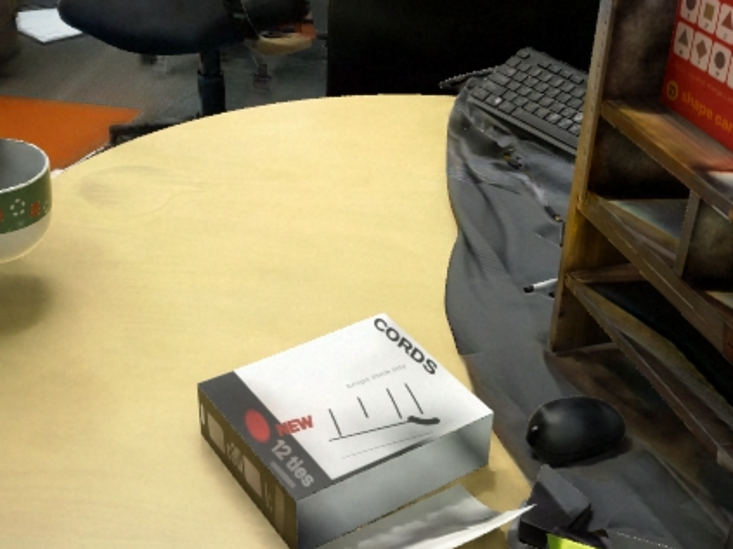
Q: Is the black mouse located at (x=590, y=432) or pixel (x=290, y=201) the nearer one? Tell me briefly.
A: The closer one is the black mouse located at (x=590, y=432).
Q: Is the white box located at (x=309, y=409) or pixel (x=392, y=54) the nearer one? Tell me briefly.
A: The closer one is the white box located at (x=309, y=409).
Q: Is pixel (x=418, y=407) or pixel (x=257, y=44) the nearer one? Tell me briefly.
A: The closer one is pixel (x=418, y=407).
Q: Is pixel (x=233, y=180) or pixel (x=340, y=54) the nearer one? Tell me briefly.
A: The closer one is pixel (x=233, y=180).
Q: Camera distance of pixel (x=208, y=80)? No need to be exact. Tell me briefly.
A: 2.7m from the camera.
Q: Find the distance between the black mouse located at (x=590, y=432) and the white box located at (x=309, y=409). No need to be exact. Tell me briefly.
A: Straight line: 0.2m.
